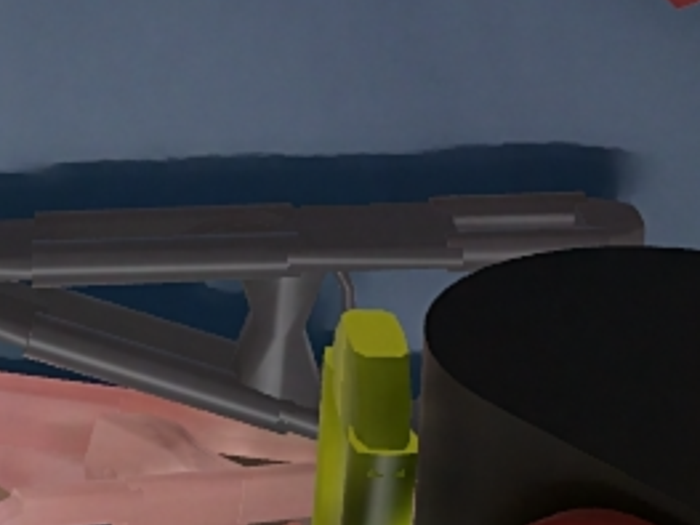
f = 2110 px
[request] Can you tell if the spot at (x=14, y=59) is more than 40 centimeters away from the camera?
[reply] No
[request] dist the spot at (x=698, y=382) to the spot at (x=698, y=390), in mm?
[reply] It comes to 1 millimeter.
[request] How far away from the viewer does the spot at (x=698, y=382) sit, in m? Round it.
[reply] The depth is 0.10 meters.
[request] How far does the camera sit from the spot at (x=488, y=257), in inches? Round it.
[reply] Somewhere near 8 inches.
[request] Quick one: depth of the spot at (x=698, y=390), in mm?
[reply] Roughly 101 millimeters.
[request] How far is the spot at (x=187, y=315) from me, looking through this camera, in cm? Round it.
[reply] Estimated at 22 centimeters.
